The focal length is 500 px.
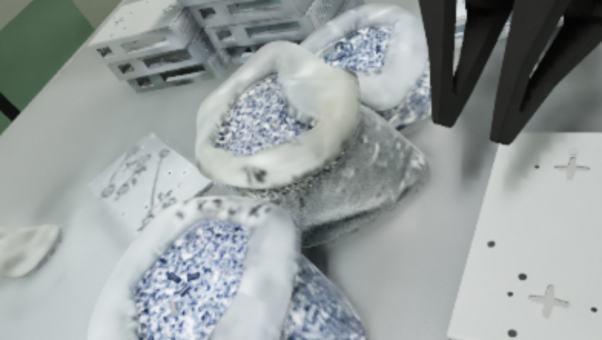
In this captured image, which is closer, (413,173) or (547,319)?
(547,319)

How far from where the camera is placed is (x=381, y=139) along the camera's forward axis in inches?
12.84

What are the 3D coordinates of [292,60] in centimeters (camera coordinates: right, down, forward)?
(-0.7, -7.7, 35.7)

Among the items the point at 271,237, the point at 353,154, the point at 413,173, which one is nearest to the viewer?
the point at 271,237

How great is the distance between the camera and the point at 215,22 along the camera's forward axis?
0.53 meters

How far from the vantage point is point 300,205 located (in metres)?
0.31

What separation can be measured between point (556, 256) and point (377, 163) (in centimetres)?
11.4

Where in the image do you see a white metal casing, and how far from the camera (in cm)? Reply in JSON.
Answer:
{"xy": [565, 273], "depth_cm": 23.7}

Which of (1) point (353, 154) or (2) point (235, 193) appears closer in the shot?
(1) point (353, 154)

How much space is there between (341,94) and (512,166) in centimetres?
10.9

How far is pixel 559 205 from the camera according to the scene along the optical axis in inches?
10.31

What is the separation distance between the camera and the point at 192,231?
12.89 inches

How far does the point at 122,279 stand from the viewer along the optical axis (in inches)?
11.99

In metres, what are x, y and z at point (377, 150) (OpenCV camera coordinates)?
(0.048, -0.012, 0.319)

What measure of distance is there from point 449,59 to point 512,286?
0.368 feet

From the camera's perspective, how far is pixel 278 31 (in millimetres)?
502

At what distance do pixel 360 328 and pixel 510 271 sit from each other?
86mm

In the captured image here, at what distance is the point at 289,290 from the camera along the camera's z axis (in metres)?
0.26
